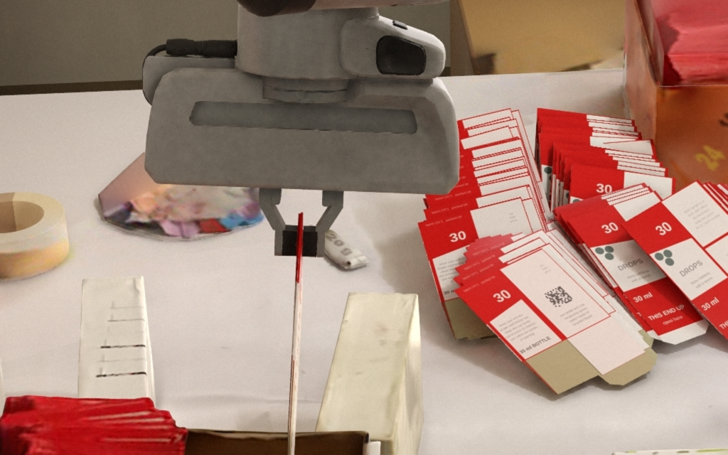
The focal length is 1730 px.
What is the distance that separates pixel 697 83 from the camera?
186.9 centimetres

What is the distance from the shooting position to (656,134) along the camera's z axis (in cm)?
188.6

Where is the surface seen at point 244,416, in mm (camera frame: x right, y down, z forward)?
(-109, 173, 1591)

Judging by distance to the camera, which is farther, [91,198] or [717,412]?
[91,198]

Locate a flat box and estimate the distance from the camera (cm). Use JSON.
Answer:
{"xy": [573, 319], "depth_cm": 166.0}

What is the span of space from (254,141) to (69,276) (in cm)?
79.6

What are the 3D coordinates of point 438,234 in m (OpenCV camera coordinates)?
(0.076, 0.007, 1.772)

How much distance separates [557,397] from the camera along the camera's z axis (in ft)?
5.254

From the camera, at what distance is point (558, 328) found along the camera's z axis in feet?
5.413

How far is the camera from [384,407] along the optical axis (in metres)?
1.349

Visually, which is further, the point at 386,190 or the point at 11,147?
the point at 11,147

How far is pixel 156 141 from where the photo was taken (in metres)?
1.093

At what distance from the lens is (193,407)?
5.274ft

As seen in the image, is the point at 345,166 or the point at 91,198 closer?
the point at 345,166

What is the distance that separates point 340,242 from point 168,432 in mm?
636

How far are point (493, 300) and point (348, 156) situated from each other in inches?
23.61

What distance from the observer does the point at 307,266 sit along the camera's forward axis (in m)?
1.845

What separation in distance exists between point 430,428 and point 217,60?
1.867ft
